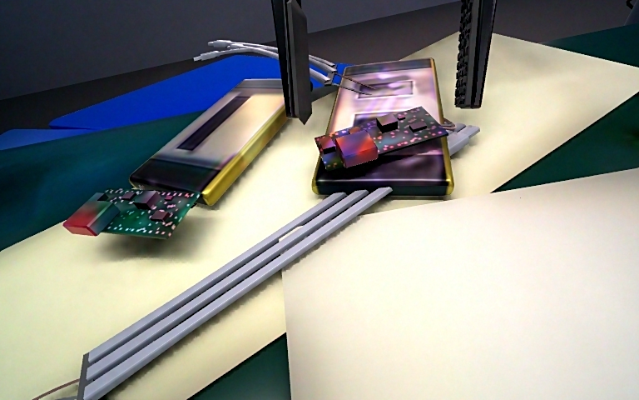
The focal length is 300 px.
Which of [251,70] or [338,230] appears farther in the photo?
[251,70]

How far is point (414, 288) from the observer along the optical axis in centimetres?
9.6

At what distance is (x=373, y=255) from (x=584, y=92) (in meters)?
0.142

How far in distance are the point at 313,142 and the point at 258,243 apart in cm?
6.9

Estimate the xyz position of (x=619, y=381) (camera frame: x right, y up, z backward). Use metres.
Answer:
(0.073, -0.044, -0.072)

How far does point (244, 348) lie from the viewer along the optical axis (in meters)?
0.094

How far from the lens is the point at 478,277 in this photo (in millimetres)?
95

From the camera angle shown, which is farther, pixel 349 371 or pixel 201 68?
pixel 201 68

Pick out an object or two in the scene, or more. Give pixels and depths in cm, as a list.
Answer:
- electronic module (375,148): 11.4 cm

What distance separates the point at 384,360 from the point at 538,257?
0.198 feet

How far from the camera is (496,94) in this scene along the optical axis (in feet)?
0.531

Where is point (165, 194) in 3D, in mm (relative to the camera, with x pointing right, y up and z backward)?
(-65, 2, -126)

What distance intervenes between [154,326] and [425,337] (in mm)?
88

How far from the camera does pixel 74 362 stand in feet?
0.333

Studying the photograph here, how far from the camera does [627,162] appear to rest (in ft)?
0.389

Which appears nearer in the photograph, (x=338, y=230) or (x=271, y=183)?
(x=338, y=230)

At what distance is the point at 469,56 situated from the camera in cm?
12.1

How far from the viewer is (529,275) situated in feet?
0.304
